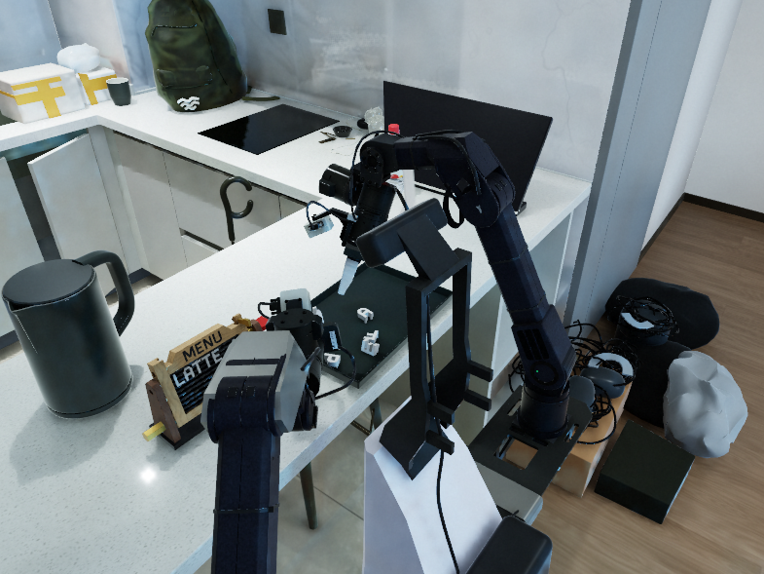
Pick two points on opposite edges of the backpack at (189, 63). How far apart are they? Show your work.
True span ≈ 38.1 cm
Edge pixels: (155, 88), (230, 34)
Apparent span = sqrt((230 - 155)^2 + (88 - 34)^2) = 92 px
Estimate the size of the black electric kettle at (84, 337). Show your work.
True span ≈ 25.1 cm
Edge pixels: (54, 260), (110, 401)
Apparent span = sqrt((110 - 54)^2 + (401 - 260)^2) = 152 px
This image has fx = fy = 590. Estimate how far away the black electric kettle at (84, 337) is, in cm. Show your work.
Distance from the camera = focal length * true span / apparent span = 590 * 25.1 / 152 = 97.4 cm
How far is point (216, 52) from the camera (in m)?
2.285
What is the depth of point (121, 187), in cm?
242.2
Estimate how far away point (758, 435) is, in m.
2.082
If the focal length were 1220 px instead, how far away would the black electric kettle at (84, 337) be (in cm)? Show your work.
Distance from the camera = focal length * true span / apparent span = 1220 * 25.1 / 152 = 201.5 cm
